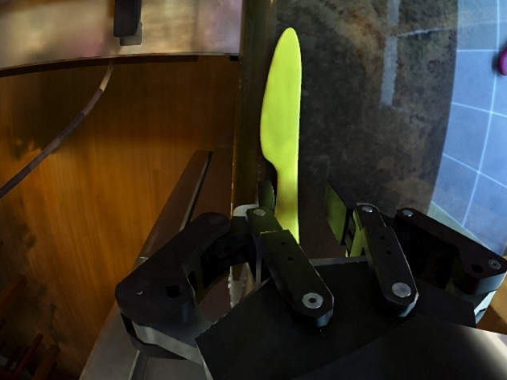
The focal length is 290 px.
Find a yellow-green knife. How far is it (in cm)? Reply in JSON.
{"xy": [282, 79], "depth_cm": 15.6}
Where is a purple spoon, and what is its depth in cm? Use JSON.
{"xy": [505, 58], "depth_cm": 14.9}
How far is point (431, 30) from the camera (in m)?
0.151
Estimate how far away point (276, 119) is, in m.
0.162
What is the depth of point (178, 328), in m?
0.071
